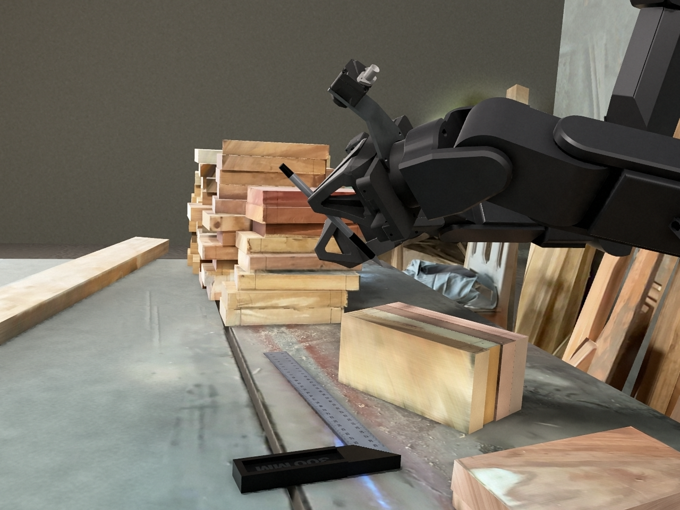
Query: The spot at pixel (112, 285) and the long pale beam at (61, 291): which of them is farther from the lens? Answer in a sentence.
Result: I'd go with the spot at pixel (112, 285).
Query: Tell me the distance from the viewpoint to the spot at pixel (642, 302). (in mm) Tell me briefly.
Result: Roughly 2101 millimetres from the viewpoint.
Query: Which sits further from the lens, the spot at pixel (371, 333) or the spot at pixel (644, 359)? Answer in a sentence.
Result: The farther one is the spot at pixel (644, 359).
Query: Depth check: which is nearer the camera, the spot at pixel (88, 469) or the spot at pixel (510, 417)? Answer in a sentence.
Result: Pretty sure it's the spot at pixel (88, 469).
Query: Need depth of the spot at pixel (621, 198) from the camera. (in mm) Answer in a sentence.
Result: The camera is 487 millimetres from the spot at pixel (621, 198).
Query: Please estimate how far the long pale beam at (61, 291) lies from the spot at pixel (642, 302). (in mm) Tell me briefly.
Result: Somewhere around 1754 millimetres.
